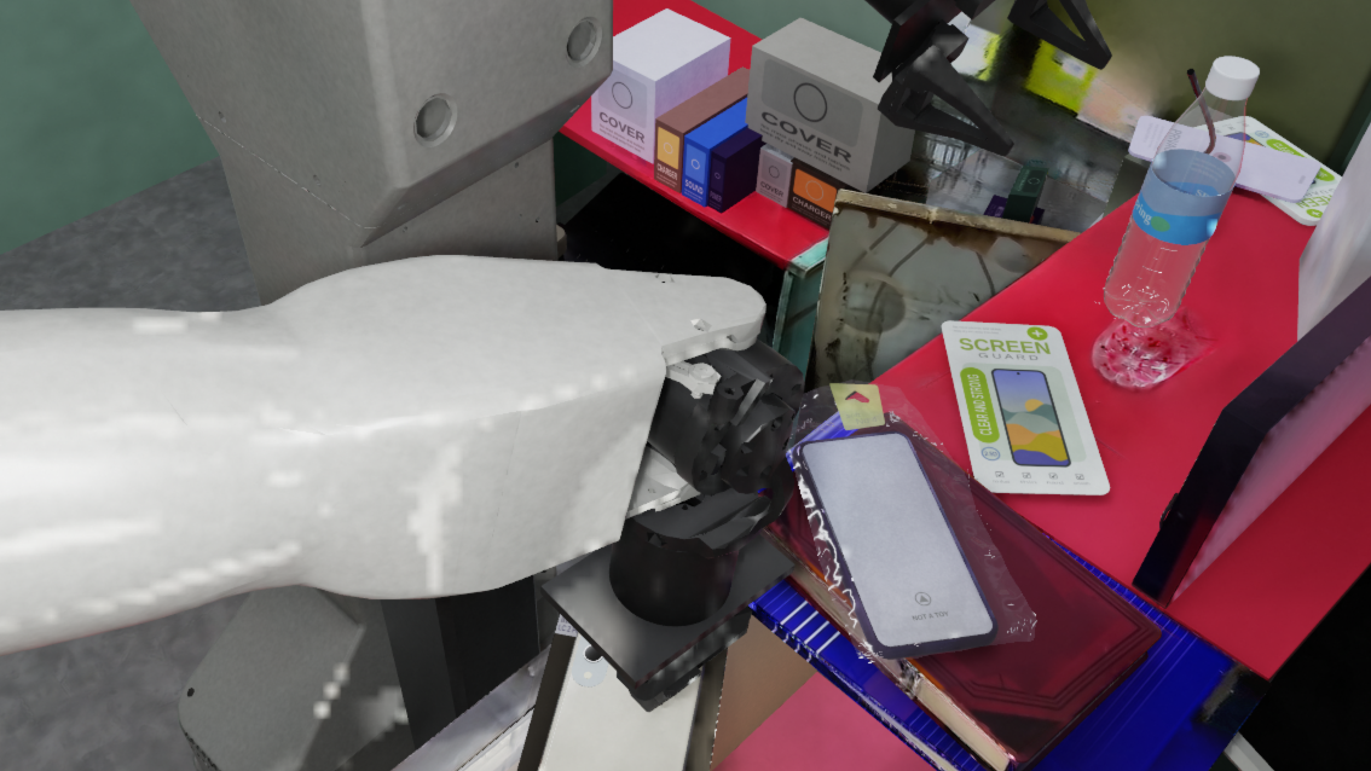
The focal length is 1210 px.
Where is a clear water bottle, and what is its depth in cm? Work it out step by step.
Pixel: (1169, 224)
Edges: (1140, 190), (1217, 223)
Span in the image = √((1217 - 1140)² + (223 - 190)²) = 84 px
Real span ≈ 5.5 cm
Depth = focal length × real span / span in the image = 1210 × 5.5 / 84 = 79.2 cm
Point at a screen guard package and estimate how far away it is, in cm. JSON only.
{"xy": [1040, 400], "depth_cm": 83.7}
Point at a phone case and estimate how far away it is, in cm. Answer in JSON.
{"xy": [862, 442], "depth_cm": 75.4}
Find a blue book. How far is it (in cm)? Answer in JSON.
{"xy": [1173, 708], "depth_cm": 66.4}
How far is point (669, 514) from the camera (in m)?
0.506
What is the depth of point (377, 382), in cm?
37.8
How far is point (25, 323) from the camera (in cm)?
35.6
